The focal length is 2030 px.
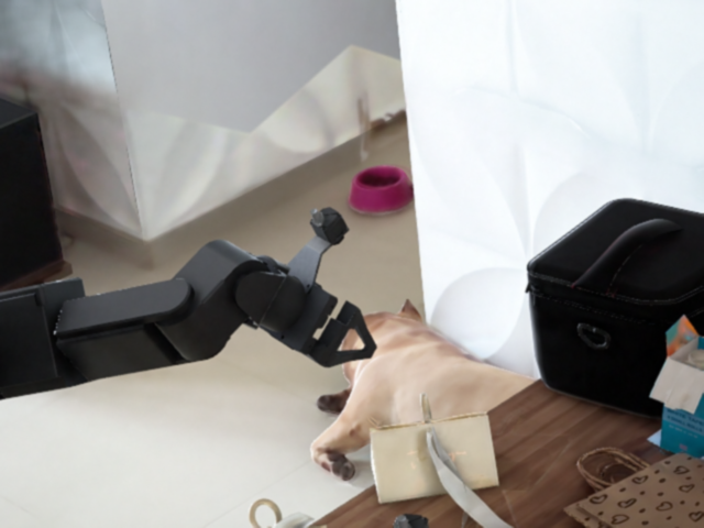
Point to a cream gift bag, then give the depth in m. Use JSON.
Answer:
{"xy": [294, 518], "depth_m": 1.993}

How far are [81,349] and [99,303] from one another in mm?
48

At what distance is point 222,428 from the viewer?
4.011m

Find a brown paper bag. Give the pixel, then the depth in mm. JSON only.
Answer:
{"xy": [586, 521], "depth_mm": 2053}

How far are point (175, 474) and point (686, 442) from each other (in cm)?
187.9

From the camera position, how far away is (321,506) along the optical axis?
3733mm

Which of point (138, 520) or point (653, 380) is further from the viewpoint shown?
point (138, 520)

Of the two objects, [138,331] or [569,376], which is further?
[569,376]

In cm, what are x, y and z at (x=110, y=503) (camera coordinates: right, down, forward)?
(-45.4, 44.9, 381.9)

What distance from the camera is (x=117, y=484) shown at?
152.50 inches

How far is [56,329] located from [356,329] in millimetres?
297

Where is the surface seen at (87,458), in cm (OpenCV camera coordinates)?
(-51.6, 37.9, 396.9)

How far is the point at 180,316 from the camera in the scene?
191.8cm

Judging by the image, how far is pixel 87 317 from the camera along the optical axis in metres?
1.960

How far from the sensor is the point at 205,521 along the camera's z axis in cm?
373.0

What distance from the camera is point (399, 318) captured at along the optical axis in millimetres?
4018

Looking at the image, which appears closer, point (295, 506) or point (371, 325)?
point (295, 506)

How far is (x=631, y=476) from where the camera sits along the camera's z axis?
2.106 m

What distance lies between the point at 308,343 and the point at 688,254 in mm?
492
